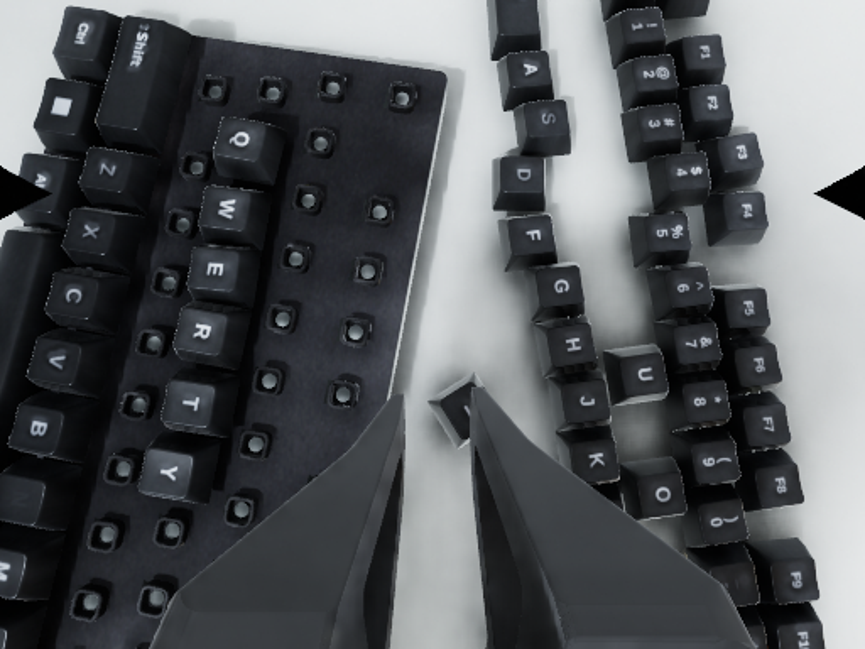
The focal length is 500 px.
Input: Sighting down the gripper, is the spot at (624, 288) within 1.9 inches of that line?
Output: nope
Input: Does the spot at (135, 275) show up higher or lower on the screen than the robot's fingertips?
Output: higher
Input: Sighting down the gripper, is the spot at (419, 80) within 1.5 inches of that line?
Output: nope
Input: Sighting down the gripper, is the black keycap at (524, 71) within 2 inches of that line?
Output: nope
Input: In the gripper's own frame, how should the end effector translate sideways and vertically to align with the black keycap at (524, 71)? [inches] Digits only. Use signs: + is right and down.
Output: [1.2, -2.8]
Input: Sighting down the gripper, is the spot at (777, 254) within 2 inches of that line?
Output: nope
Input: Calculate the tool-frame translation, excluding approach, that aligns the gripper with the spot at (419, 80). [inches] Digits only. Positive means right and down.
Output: [-0.2, -2.7]
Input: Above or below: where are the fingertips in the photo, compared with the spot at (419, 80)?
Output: below
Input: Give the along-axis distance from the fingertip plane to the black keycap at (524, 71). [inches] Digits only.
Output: 3.5
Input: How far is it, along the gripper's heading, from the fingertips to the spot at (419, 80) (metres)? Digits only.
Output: 0.082
